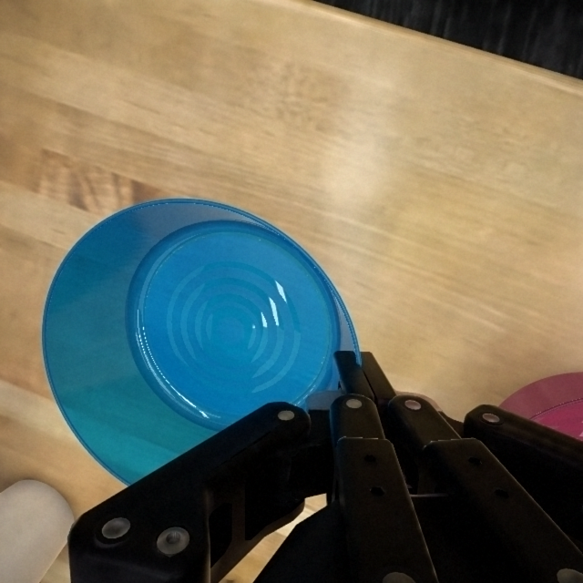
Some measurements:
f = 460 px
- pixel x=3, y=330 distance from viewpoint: 0.295 m.
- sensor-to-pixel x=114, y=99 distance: 0.240 m.
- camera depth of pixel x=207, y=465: 0.091 m.
